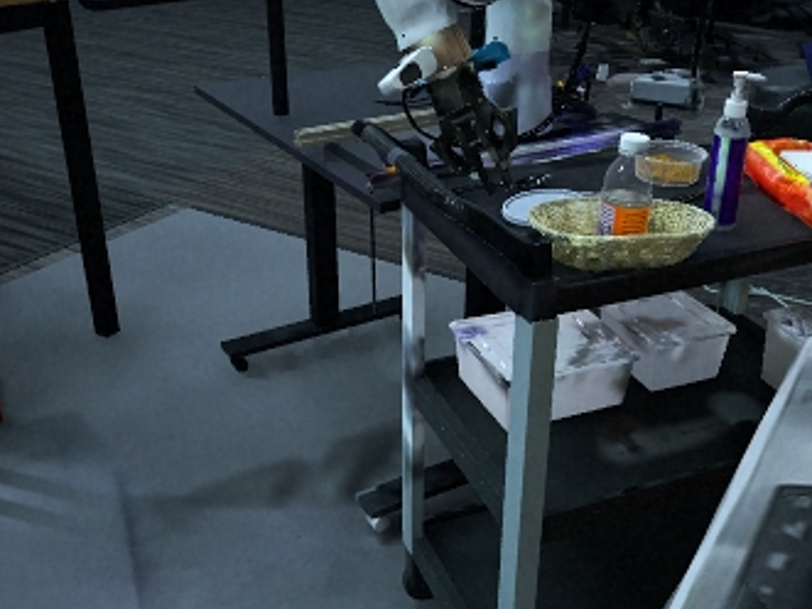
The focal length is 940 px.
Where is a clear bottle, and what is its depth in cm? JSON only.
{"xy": [634, 209], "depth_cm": 112.6}
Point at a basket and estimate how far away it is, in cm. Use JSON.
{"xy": [599, 256], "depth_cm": 111.1}
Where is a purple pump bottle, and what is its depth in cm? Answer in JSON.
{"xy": [732, 138], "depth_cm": 121.7}
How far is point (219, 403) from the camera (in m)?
2.34
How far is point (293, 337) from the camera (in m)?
2.50
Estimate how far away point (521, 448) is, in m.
1.16
